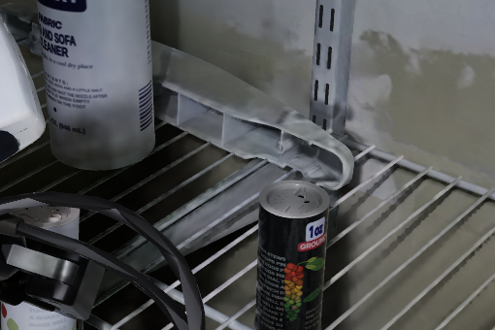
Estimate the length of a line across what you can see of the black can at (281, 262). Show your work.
Actual size ≈ 3.9 cm
Endpoints: (257, 262), (324, 264)
Size in the image = √((324 − 257)² + (264 − 262)²) = 67 px
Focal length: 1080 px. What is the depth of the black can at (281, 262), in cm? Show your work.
Depth = focal length × actual size ÷ size in the image = 1080 × 3.9 ÷ 67 = 62.9 cm
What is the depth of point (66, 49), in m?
0.761
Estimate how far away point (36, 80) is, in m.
1.139
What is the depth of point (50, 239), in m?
0.392
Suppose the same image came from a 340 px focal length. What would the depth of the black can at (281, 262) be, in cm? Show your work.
Depth = focal length × actual size ÷ size in the image = 340 × 3.9 ÷ 67 = 19.8 cm
